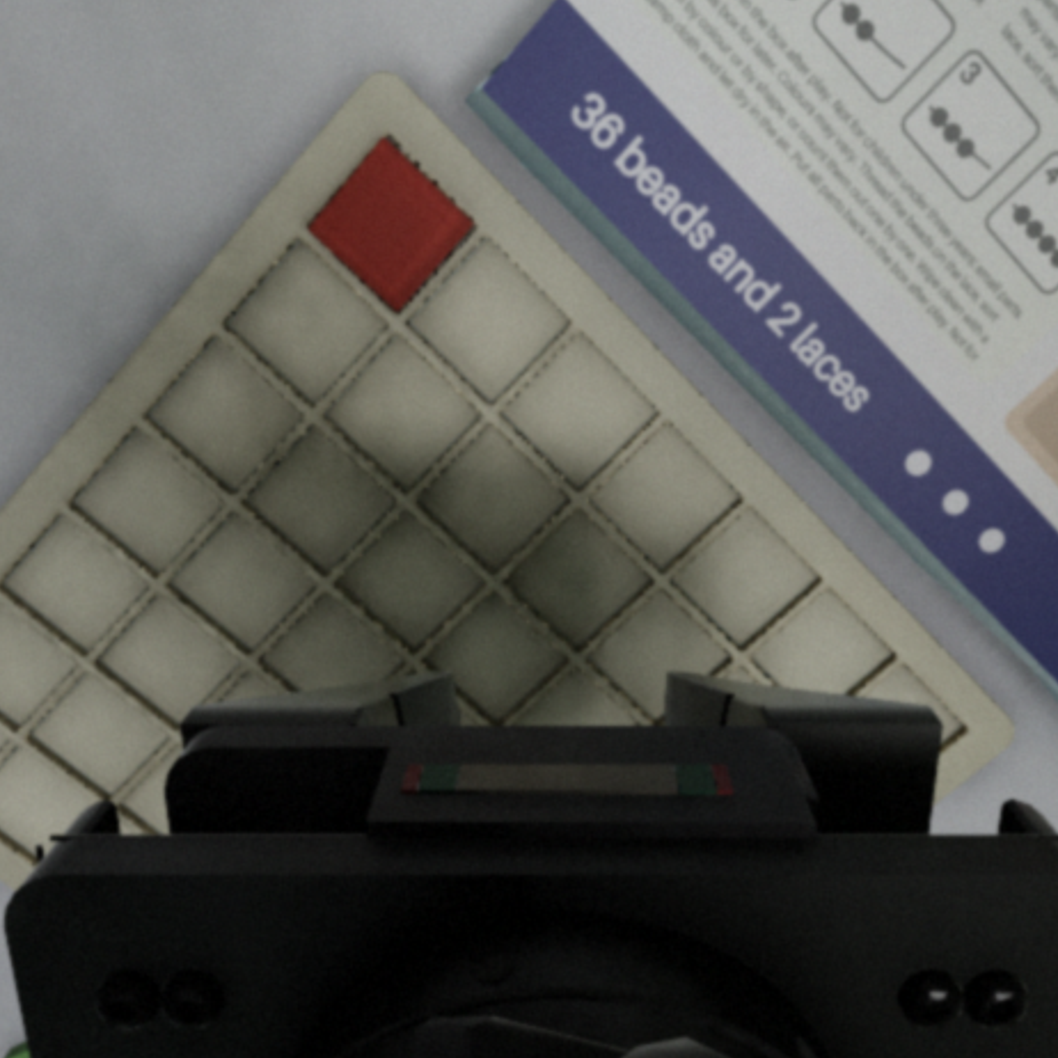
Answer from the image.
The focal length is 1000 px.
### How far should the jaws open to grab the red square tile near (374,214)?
2.5 cm

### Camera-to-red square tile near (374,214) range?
21.1 cm

